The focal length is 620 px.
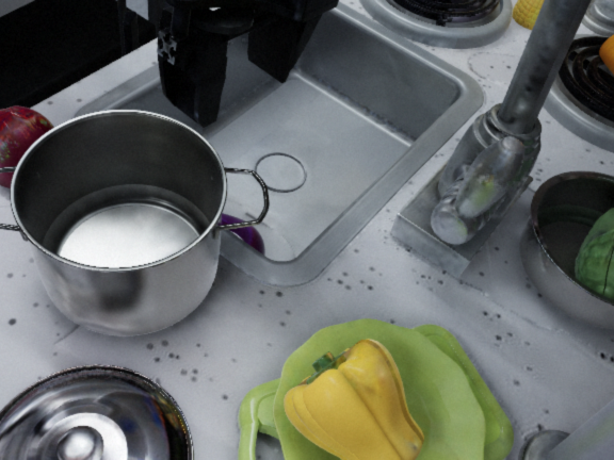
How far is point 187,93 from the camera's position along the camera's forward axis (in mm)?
288

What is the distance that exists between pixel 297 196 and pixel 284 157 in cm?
4.1

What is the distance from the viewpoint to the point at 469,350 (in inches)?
13.03

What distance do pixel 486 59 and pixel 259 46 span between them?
9.66 inches

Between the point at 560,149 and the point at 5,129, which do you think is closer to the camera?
the point at 5,129

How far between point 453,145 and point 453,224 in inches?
4.77

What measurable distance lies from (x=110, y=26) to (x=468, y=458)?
56.0 cm

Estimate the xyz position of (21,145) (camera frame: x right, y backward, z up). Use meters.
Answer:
(-0.150, -0.323, 0.045)

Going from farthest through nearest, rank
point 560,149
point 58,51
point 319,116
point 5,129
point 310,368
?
point 58,51 → point 319,116 → point 560,149 → point 5,129 → point 310,368

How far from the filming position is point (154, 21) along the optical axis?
2.279 ft

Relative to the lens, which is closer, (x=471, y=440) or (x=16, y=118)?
(x=471, y=440)

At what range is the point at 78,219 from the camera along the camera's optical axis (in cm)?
33.6

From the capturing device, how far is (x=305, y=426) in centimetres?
25.1

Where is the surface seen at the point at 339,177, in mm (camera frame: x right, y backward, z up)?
(25, -486, 41)

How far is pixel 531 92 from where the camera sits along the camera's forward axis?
0.307 meters

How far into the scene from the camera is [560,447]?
28.3 cm

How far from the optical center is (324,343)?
0.977ft
